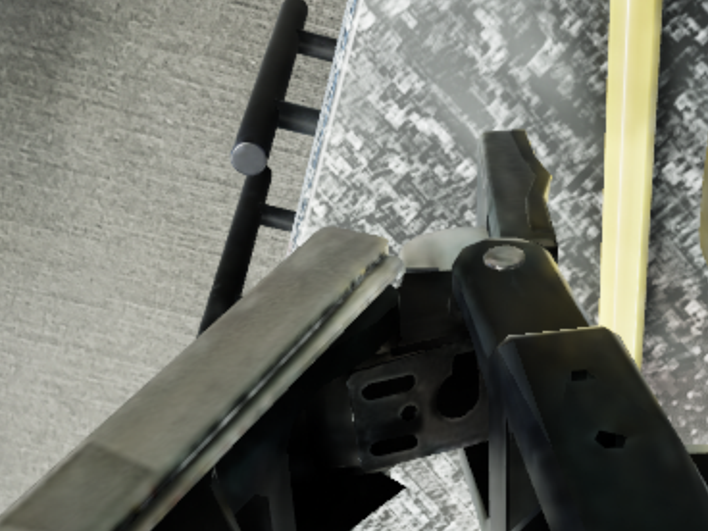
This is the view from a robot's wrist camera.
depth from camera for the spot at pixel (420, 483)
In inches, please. Around 9.5 in.
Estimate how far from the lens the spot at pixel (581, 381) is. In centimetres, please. Around 9.9 cm.
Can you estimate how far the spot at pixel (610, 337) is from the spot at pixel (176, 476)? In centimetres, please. Around 4.1 cm.
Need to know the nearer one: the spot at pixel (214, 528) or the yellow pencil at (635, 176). The spot at pixel (214, 528).
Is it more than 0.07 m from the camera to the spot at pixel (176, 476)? Yes.
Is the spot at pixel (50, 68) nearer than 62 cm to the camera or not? No.
